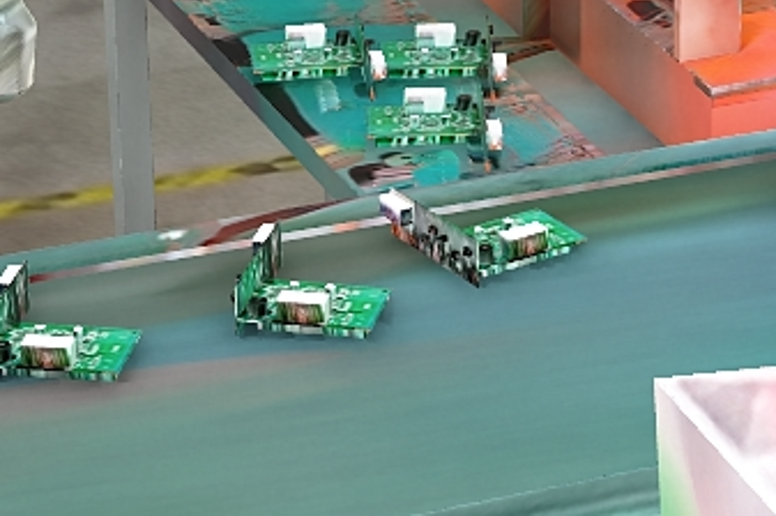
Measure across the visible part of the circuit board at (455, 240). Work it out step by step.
Real span ≈ 11.5 cm
Edges: (391, 231), (561, 255)
Apparent span = √((561 − 391)² + (255 − 231)²) = 172 px
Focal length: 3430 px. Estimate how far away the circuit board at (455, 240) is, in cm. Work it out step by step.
Depth = focal length × real span / apparent span = 3430 × 11.5 / 172 = 229.3 cm
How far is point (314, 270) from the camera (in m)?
2.182
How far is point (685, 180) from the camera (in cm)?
232.6
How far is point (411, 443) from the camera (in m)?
1.967
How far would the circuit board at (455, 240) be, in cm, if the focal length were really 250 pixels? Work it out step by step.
Depth = focal length × real span / apparent span = 250 × 11.5 / 172 = 16.7 cm
